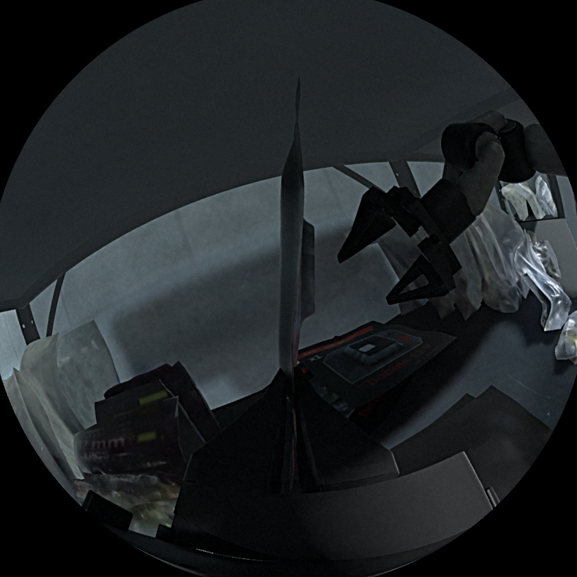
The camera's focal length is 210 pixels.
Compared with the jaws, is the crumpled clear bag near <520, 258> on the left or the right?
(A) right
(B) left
(A) right

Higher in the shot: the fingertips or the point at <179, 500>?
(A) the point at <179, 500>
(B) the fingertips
(B) the fingertips

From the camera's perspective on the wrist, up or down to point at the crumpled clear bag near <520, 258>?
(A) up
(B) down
(A) up

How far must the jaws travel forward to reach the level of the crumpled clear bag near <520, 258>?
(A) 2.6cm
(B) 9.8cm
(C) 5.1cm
(B) 9.8cm

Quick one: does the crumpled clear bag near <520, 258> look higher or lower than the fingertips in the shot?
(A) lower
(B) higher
(B) higher

